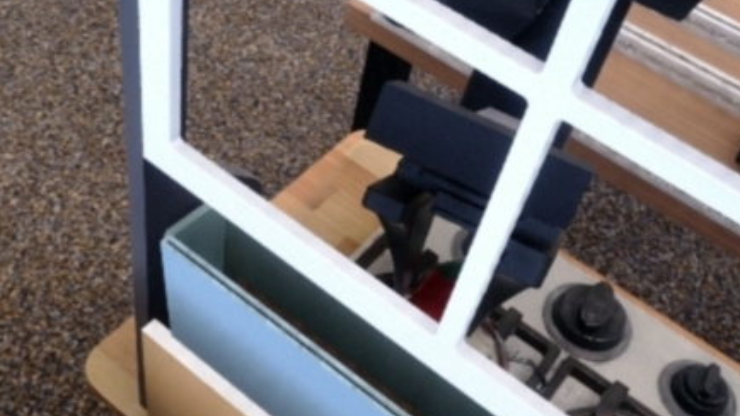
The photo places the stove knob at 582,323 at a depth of fifty-seven centimetres.
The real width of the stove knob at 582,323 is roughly five centimetres.
